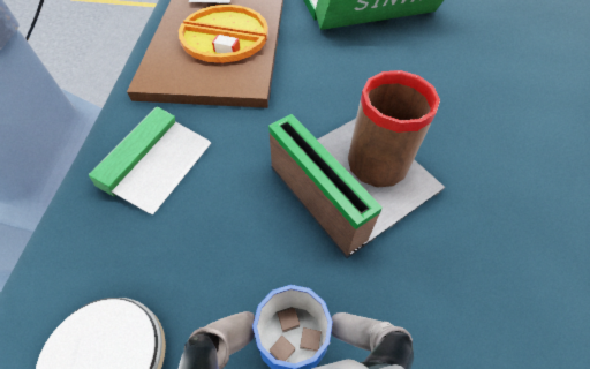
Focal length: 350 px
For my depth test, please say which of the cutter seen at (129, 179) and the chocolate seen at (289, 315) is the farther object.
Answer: the cutter
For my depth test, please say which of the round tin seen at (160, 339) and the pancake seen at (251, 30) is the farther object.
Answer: the pancake
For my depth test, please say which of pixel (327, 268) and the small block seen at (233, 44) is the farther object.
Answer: the small block seen at (233, 44)
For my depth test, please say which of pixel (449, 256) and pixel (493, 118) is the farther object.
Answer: pixel (493, 118)
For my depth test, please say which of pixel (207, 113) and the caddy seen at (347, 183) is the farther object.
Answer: pixel (207, 113)
